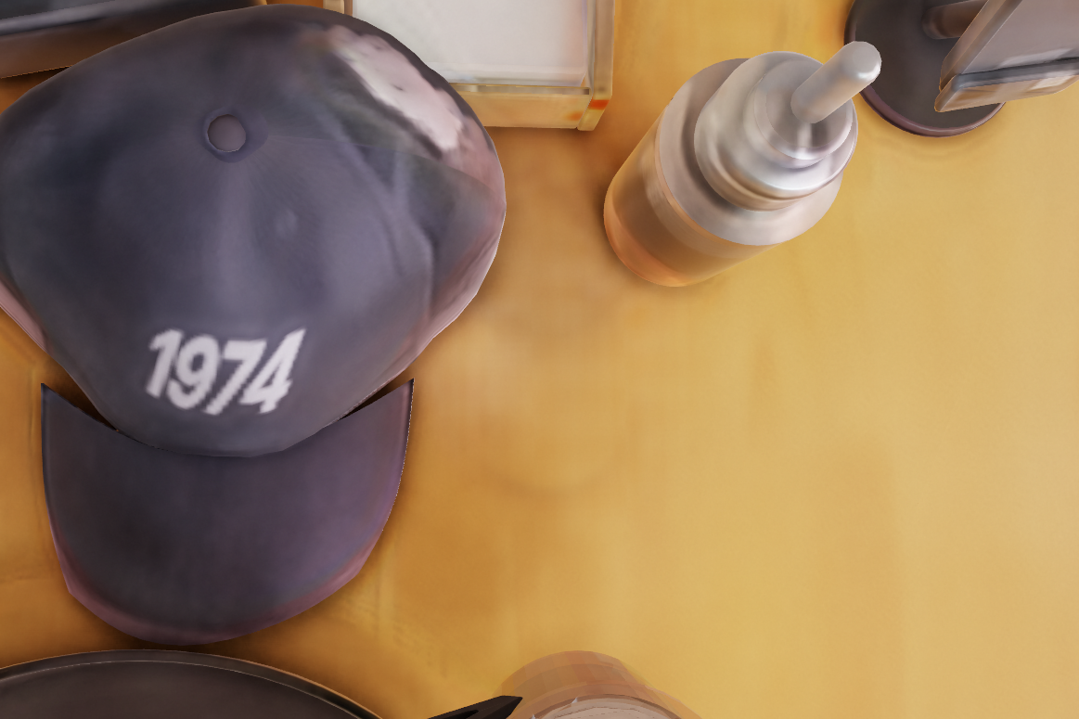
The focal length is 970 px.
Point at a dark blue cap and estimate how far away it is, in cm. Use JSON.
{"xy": [265, 177], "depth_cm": 34.7}
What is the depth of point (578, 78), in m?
0.410
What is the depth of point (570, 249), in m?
0.453
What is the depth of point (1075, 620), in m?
0.466
